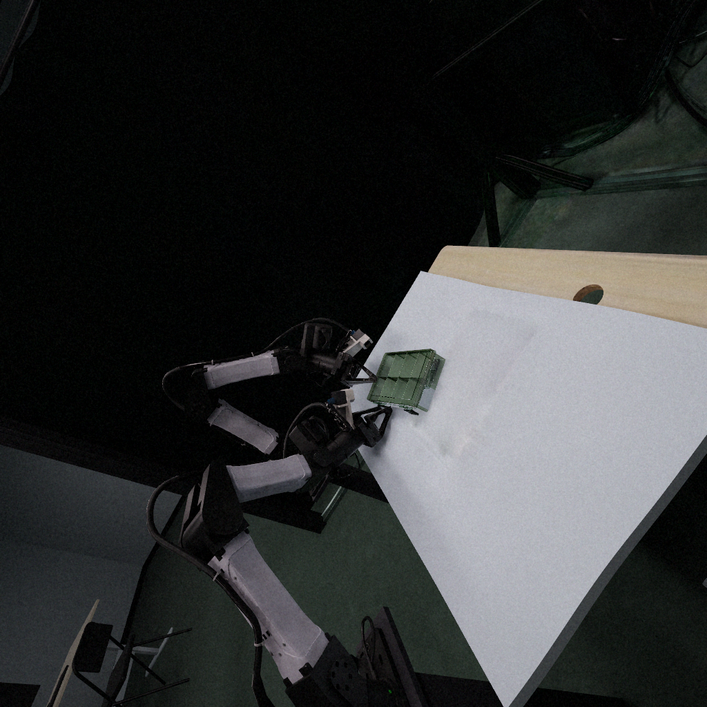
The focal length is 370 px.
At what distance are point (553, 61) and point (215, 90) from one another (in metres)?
1.342

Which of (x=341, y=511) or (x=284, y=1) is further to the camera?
(x=341, y=511)

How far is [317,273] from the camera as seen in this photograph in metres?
1.795

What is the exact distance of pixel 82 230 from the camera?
4.914 feet

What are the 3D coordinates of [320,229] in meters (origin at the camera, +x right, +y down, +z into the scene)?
(-0.157, -0.583, 1.746)

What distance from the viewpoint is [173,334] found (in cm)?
171.5

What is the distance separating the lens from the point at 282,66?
1574 mm

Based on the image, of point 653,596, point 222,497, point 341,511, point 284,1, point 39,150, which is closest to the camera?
point 222,497

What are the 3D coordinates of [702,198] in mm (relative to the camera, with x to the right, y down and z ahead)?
(1079, -479, 1147)

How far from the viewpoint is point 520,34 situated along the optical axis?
1402mm

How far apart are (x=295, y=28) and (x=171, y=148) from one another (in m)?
0.729

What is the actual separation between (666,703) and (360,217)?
1.821m

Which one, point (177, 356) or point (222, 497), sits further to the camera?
point (177, 356)

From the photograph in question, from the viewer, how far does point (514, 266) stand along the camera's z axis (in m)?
0.797

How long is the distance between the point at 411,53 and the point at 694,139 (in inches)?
44.53

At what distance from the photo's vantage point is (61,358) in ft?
5.262

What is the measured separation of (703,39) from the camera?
4.625ft
